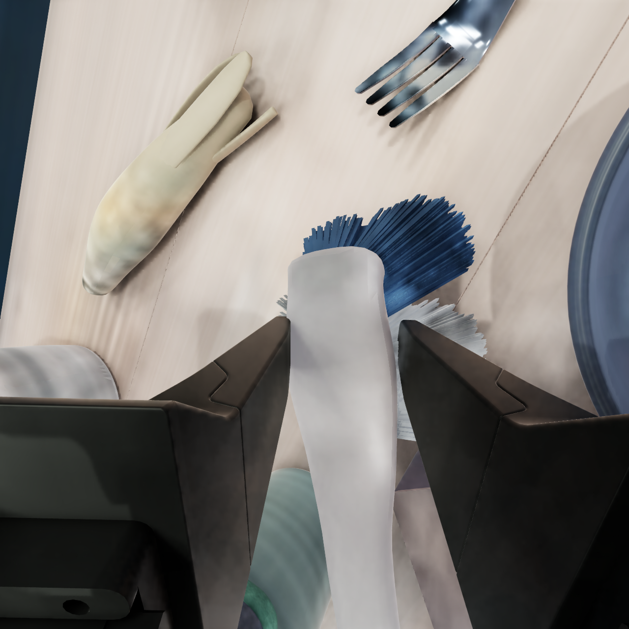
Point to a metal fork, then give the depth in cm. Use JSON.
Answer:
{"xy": [467, 19], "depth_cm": 15.1}

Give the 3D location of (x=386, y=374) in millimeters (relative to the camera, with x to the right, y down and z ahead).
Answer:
(18, 15, 105)

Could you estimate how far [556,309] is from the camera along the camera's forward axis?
0.154m

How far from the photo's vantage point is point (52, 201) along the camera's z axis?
0.921 ft

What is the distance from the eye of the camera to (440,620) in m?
0.146

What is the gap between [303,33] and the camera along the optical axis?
0.184m

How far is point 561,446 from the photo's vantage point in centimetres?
4.9

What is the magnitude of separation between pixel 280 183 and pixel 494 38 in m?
0.102

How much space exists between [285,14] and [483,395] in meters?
0.194

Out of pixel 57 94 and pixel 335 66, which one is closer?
pixel 335 66

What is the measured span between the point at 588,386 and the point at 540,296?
0.223 ft

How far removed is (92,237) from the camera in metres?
0.222

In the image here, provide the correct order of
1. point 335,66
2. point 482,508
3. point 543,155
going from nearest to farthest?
point 482,508 → point 543,155 → point 335,66

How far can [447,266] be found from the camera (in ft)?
0.393

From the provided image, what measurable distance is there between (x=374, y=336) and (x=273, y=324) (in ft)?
0.080

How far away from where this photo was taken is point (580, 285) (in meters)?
0.094

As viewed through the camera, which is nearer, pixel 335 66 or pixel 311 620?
pixel 311 620

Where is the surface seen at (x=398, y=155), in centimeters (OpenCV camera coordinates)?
(3.5, -6.6, 17.2)

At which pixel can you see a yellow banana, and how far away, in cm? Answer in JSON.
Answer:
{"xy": [186, 162], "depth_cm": 19.5}
